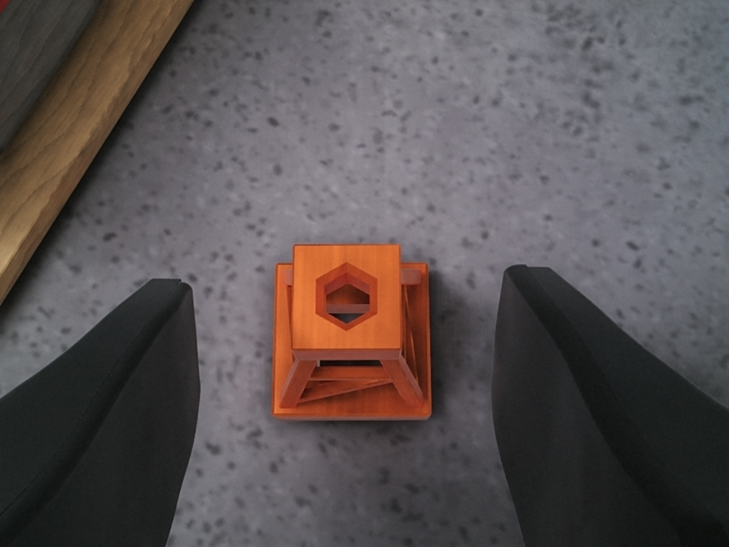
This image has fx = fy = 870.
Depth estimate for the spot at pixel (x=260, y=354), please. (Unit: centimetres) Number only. 17.5
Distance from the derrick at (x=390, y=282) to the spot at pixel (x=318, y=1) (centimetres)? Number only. 8.8
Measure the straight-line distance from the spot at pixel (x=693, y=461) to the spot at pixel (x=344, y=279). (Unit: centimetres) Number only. 7.9
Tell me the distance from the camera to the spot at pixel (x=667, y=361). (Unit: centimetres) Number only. 17.4
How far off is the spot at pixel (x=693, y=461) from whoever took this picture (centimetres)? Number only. 6.9
